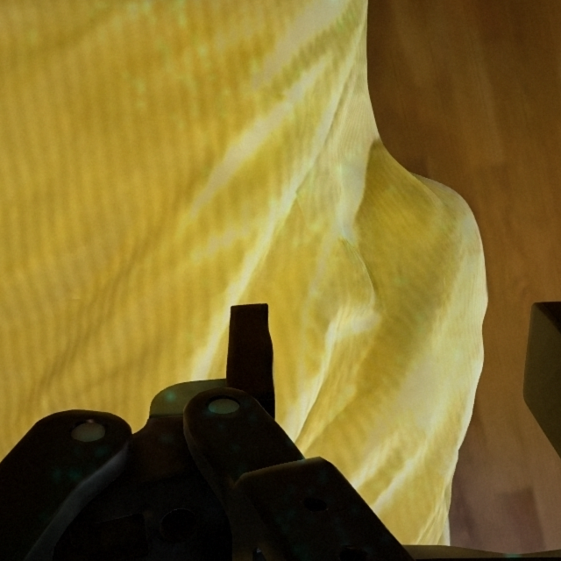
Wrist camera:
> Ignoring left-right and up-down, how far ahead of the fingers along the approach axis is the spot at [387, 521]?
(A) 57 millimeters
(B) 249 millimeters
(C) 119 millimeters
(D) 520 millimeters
B
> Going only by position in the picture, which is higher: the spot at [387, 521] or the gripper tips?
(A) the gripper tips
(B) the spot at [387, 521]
A
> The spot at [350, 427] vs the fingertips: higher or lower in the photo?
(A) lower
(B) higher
A
